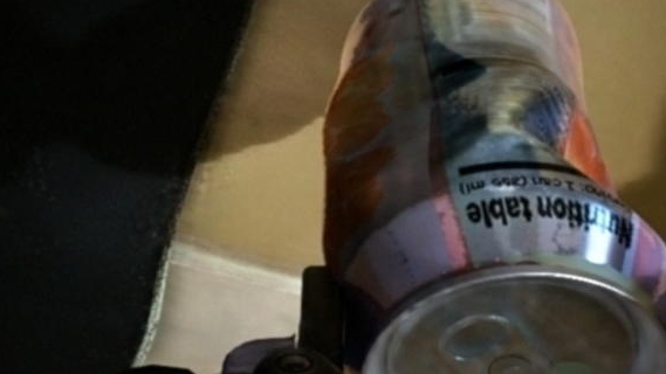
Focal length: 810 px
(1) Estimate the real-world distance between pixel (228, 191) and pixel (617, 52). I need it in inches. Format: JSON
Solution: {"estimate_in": 6.5}
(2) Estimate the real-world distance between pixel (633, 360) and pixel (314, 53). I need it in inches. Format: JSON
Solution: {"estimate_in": 7.5}
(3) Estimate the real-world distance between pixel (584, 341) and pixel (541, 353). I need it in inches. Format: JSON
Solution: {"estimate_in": 0.3}
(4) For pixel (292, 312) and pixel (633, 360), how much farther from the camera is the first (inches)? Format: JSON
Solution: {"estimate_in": 8.7}
